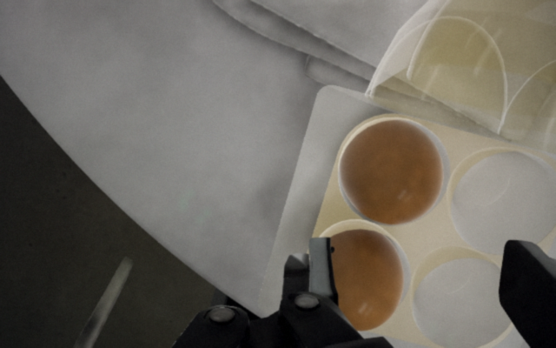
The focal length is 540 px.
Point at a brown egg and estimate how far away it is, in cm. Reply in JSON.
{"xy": [391, 181], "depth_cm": 19.8}
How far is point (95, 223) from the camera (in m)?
1.032
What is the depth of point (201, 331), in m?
0.108
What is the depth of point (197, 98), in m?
0.252
